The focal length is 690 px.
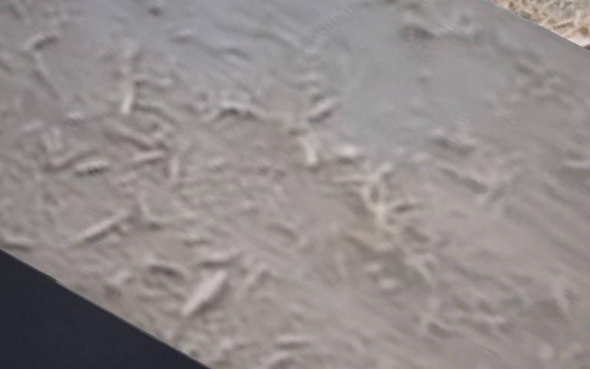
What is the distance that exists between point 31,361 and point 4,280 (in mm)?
12

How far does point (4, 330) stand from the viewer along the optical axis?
0.319 ft

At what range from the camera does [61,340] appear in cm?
9.6

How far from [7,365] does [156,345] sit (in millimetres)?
22

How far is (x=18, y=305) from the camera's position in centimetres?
9.7

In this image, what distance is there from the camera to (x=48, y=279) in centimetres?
9.6

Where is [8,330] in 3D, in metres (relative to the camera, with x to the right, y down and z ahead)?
(-0.041, 0.021, 0.097)

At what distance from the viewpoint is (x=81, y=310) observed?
0.10 m

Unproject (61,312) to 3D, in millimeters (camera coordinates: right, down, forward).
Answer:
(-33, 18, 96)

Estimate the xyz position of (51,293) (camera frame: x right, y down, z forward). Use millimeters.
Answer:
(-34, 15, 96)

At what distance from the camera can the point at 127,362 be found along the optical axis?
0.313 ft

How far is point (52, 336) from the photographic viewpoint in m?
0.10

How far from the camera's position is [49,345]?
3.81 inches

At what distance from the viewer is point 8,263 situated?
96 millimetres
